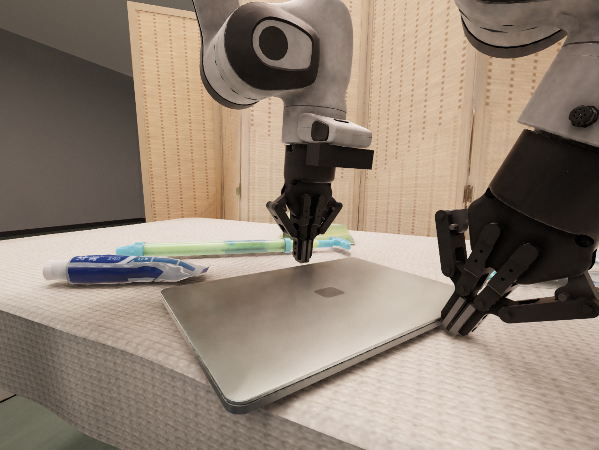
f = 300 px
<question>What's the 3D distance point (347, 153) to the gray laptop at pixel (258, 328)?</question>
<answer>About 229 millimetres.</answer>
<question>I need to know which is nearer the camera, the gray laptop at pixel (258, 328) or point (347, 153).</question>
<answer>The gray laptop at pixel (258, 328).</answer>
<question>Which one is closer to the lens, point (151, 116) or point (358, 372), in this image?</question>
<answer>Point (358, 372).</answer>
